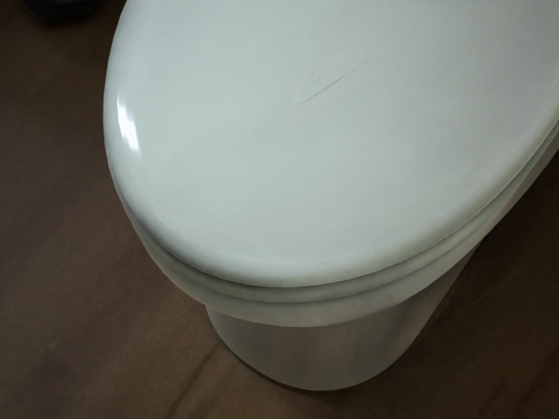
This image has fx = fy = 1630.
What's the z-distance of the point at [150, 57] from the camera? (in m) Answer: About 1.27 m
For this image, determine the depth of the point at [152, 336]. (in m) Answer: About 1.66 m
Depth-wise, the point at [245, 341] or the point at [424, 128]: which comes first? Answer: The point at [424, 128]
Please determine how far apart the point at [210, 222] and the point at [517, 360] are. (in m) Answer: About 0.55 m
